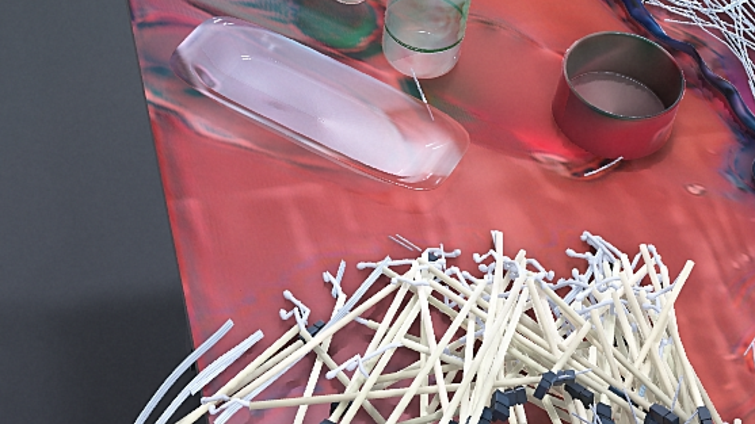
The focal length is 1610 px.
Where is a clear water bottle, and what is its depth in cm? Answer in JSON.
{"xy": [435, 2], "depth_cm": 125.0}
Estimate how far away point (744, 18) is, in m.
1.391
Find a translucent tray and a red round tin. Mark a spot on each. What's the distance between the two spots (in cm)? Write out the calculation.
Translucent tray: at (269, 86), depth ~ 128.8 cm
Red round tin: at (607, 80), depth ~ 134.2 cm
Offset across the image ~ 27.7 cm
Depth offset = 134.2 - 128.8 = 5.4 cm
Total distance = sqrt(offset across the image**2 + depth offset**2) = sqrt(27.7**2 + 5.4**2) = 28.2 cm
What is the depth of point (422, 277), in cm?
115.8
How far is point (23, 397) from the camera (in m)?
1.810
